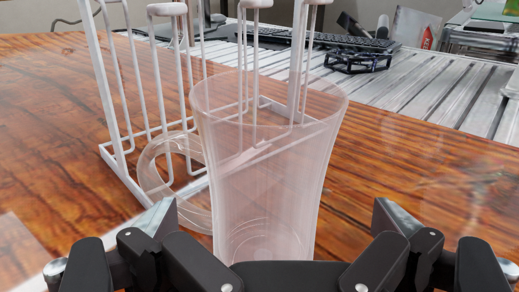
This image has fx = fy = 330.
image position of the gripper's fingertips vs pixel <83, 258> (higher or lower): higher
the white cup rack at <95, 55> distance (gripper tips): 18 cm
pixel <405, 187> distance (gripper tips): 20 cm
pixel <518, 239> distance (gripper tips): 22 cm
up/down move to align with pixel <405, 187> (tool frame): 6 cm down
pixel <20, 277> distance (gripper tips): 19 cm
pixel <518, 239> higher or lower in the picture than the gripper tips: lower
